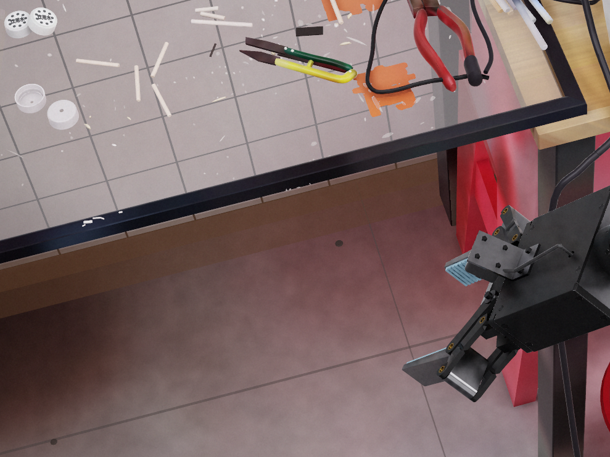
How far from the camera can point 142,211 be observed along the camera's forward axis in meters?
1.879

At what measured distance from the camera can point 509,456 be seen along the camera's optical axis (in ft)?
8.504

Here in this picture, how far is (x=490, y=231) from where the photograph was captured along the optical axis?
8.356ft

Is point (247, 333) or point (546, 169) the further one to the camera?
point (247, 333)

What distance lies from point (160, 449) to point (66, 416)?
0.477 feet

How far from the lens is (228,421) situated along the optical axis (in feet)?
8.761

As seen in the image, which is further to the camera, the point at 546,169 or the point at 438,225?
the point at 438,225

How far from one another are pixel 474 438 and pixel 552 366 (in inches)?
14.16

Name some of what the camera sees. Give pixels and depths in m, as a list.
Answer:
- white bottle cap (39, 100): 1.990 m
- thin black cable (487, 68): 1.931 m
- red handled pliers (425, 2): 1.988 m
- clear glue stick (519, 6): 1.967 m
- thick black cable (596, 156): 1.889 m

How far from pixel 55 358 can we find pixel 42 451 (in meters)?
0.150

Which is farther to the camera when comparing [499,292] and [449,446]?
[449,446]

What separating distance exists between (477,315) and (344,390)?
1278 millimetres

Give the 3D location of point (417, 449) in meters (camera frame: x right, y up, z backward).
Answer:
(0.148, -0.292, -2.613)

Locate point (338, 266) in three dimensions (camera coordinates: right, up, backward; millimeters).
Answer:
(48, -54, -2802)

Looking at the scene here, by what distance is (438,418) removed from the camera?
2.638 metres

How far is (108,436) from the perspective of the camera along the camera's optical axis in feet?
8.783

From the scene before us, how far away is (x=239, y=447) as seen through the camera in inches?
104.12

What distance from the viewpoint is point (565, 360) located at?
2.103 m
